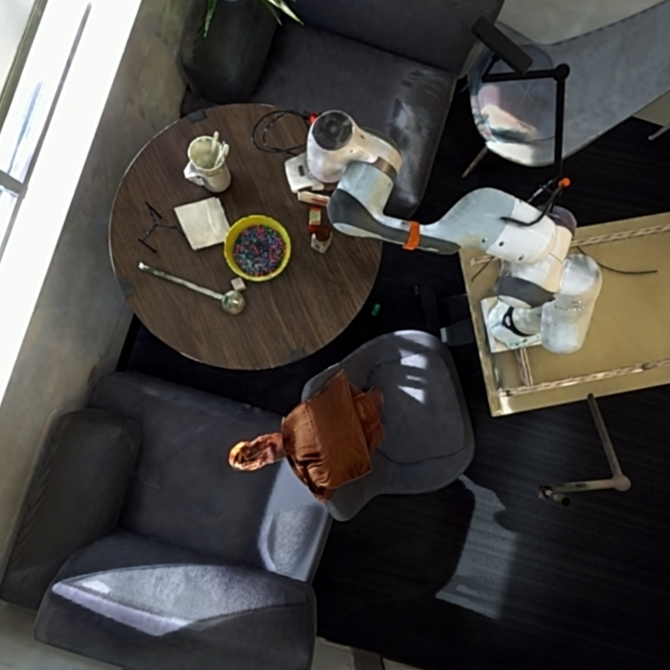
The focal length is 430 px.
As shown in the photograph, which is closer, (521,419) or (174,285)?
(174,285)

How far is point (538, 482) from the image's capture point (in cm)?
223.8

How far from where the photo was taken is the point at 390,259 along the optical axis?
2287 millimetres

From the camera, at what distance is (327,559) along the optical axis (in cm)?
213.6

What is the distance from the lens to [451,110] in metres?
2.38

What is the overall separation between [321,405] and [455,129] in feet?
5.88

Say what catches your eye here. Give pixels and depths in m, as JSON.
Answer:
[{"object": "white mug", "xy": [223, 179], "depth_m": 1.159}, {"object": "orange cloth", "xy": [327, 457], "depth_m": 1.379}, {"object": "yellow bowl", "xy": [231, 238], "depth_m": 1.146}, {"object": "napkins", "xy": [202, 232], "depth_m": 1.184}, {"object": "silver utensil", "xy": [235, 302], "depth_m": 1.140}]

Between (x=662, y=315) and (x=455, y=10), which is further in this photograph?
(x=455, y=10)

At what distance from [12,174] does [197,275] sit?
741mm

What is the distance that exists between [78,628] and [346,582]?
1.23 m

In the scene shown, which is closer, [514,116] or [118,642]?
[118,642]

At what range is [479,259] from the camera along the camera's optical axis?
1.51m

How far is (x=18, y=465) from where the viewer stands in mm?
1491

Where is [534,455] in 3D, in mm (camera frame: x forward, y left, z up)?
(2249, -1052, -639)

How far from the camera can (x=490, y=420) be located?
88.55 inches

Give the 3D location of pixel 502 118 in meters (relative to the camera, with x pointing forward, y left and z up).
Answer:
(2.002, -0.771, 0.993)

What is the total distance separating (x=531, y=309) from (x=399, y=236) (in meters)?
0.65

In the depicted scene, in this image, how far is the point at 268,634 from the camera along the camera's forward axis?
4.809 ft
